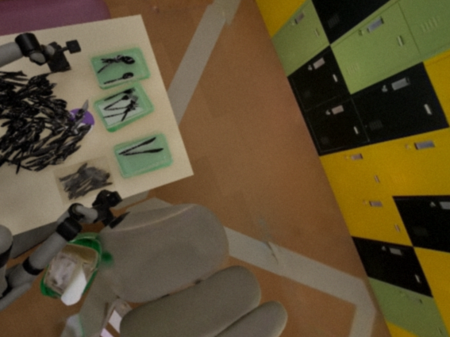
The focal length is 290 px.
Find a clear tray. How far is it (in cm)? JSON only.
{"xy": [144, 97], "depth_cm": 132.1}
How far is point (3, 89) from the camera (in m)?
1.183
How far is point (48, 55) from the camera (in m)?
1.010
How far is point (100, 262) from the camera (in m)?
1.385
